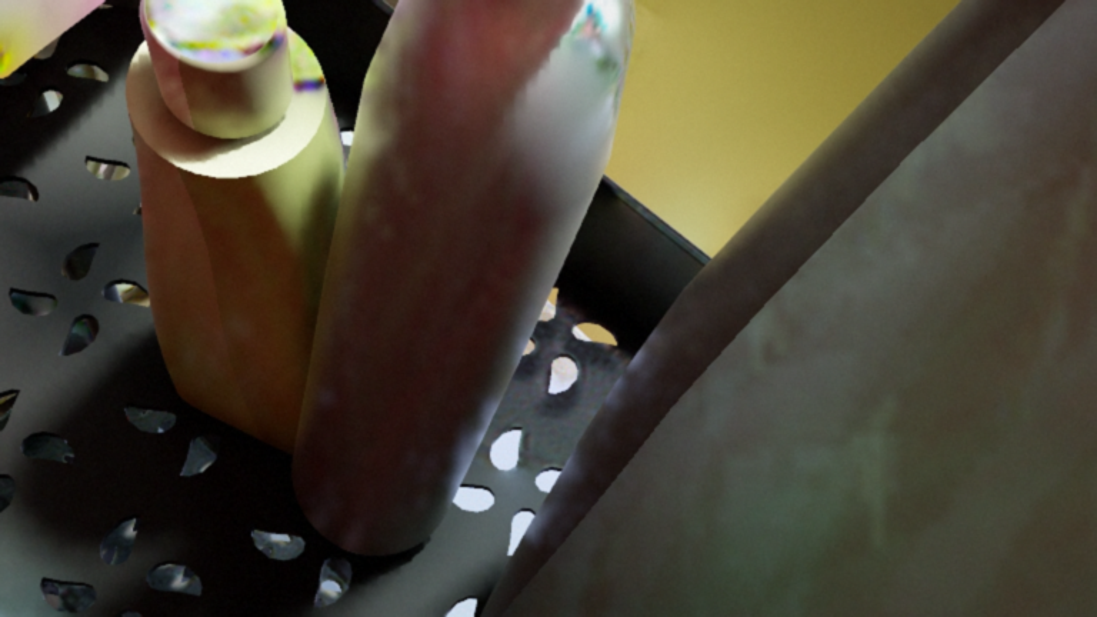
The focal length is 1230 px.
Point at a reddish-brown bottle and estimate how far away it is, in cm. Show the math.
Location: (400, 354)
Edges: (331, 243), (552, 288)
Size in the image = sqrt((552 - 331)^2 + (288 - 243)^2) = 226 px
True size: about 2.5 cm
Distance from the camera = focal length * true size / size in the image = 1230 * 2.5 / 226 = 13.6 cm
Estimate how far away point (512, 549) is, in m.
0.549
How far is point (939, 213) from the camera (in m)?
0.069
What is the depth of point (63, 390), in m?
0.193
